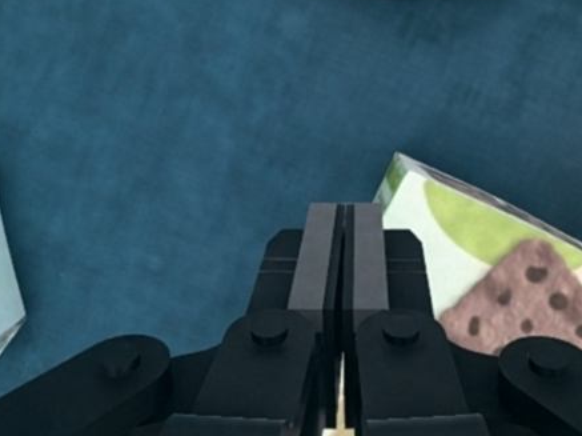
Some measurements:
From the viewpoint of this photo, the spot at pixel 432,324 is 9.6 centimeters away.
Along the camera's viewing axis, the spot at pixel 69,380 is 9.1 centimeters out.
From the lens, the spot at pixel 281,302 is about 11.2 centimeters away.
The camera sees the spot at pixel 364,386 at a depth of 8.6 centimeters.
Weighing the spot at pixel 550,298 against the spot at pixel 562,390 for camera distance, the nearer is the spot at pixel 562,390.
